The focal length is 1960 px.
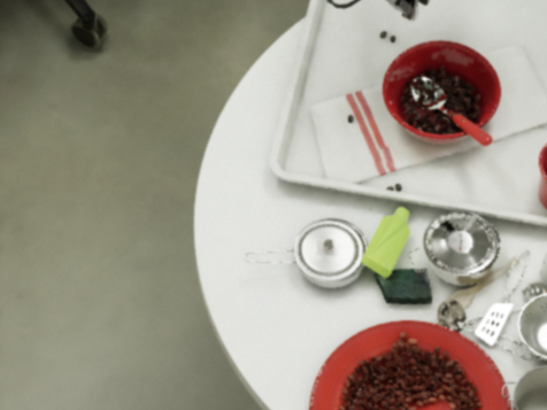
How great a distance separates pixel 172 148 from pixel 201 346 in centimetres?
41.4

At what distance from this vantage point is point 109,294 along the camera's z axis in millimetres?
3466

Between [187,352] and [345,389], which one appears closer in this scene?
[345,389]

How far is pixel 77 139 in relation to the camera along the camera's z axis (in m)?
3.637

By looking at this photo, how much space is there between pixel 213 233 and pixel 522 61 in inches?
20.47

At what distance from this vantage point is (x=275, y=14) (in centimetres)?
378.0

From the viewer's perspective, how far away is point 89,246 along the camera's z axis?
351.8 centimetres

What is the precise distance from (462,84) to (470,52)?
1.93 inches

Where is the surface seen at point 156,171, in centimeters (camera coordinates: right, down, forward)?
(-21.4, -6.1, 359.8)

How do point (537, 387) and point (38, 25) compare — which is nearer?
point (537, 387)

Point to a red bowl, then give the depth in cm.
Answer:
[487,80], 275.1 cm

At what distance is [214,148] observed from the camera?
275.9 centimetres

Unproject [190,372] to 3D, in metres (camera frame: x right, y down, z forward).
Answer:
(-0.144, 0.290, 3.384)

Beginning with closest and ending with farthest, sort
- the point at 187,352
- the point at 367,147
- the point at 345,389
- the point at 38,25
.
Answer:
the point at 345,389 → the point at 367,147 → the point at 187,352 → the point at 38,25

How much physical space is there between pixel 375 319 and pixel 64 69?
4.242 feet

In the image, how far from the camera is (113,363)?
3396 mm

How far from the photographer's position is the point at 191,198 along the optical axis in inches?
140.46

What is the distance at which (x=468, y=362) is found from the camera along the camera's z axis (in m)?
2.558
